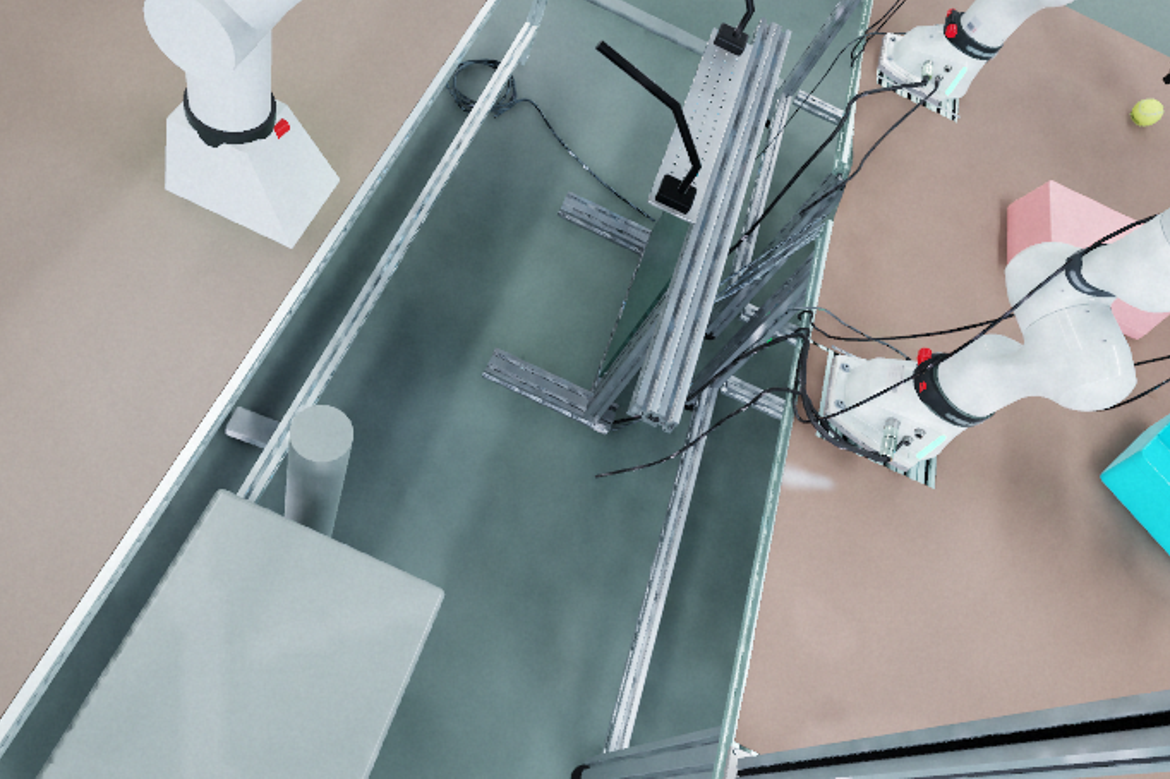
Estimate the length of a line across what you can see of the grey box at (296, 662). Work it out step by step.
True size ≈ 36.8 cm
Opposite edges: (163, 578), (390, 722)
Size in pixels = √((390 - 163)² + (722 - 578)²) = 269 px
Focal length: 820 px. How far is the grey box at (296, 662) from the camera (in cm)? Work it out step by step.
Depth = focal length · true size / size in pixels = 820 · 36.8 / 269 = 112.2 cm
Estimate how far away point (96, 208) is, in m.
1.260
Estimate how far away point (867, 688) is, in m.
1.207
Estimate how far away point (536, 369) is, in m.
2.163
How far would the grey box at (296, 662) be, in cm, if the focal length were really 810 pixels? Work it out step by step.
Depth = focal length · true size / size in pixels = 810 · 36.8 / 269 = 110.8 cm
